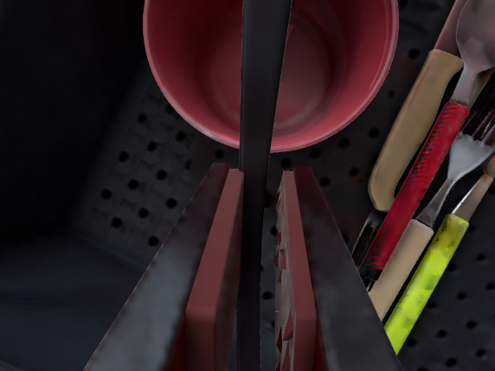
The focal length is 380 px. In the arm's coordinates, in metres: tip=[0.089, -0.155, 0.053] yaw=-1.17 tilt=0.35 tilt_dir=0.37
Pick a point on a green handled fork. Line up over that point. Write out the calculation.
Green handled fork: at (449, 243)
Where the gripper would land: (259, 186)
Error right in the picture ≈ 0.111 m
Error up in the picture ≈ -0.027 m
Picture right, in the arm's axes = (cos(yaw), sin(yaw)) = (cos(-1.17), sin(-1.17)) = (0.390, -0.921)
Picture up, in the arm's axes = (-sin(yaw), cos(yaw)) = (0.921, 0.390)
Move = error right × picture right + error up × picture up = 0.111 × (0.390, -0.921) + (-0.027) × (0.921, 0.390) = (0.018, -0.113) m
Goal = tip + move = (0.089, -0.155) + (0.018, -0.113) = (0.107, -0.268) m
Distance to move = √(0.018² + (-0.113)²) = 0.114 m
Lined up before moving (within 0.02 m)? 0.114 ≥ 0.02, so no
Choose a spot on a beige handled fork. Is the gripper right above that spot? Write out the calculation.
Beige handled fork: at (392, 281)
Where the gripper would land: (259, 186)
Error right in the picture ≈ 0.080 m
Error up in the picture ≈ -0.051 m
Picture right, in the arm's axes = (cos(yaw), sin(yaw)) = (cos(-1.17), sin(-1.17)) = (0.390, -0.921)
Picture up, in the arm's axes = (-sin(yaw), cos(yaw)) = (0.921, 0.390)
Move = error right × picture right + error up × picture up = 0.080 × (0.390, -0.921) + (-0.051) × (0.921, 0.390) = (-0.016, -0.094) m
Goal = tip + move = (0.089, -0.155) + (-0.016, -0.094) = (0.073, -0.249) m
Distance to move = √((-0.016)² + (-0.094)²) = 0.095 m
Lined up (within 0.02 m)? 0.095 ≥ 0.02, so no
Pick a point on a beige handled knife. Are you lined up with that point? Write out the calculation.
Beige handled knife: at (439, 60)
Where the gripper would land: (259, 186)
Error right in the picture ≈ 0.097 m
Error up in the picture ≈ 0.076 m
Picture right, in the arm's axes = (cos(yaw), sin(yaw)) = (cos(-1.17), sin(-1.17)) = (0.390, -0.921)
Picture up, in the arm's axes = (-sin(yaw), cos(yaw)) = (0.921, 0.390)
Move = error right × picture right + error up × picture up = 0.097 × (0.390, -0.921) + 0.076 × (0.921, 0.390) = (0.108, -0.060) m
Goal = tip + move = (0.089, -0.155) + (0.108, -0.060) = (0.197, -0.215) m
Distance to move = √(0.108² + (-0.060)²) = 0.124 m
Lined up (within 0.02 m)? 0.124 ≥ 0.02, so no
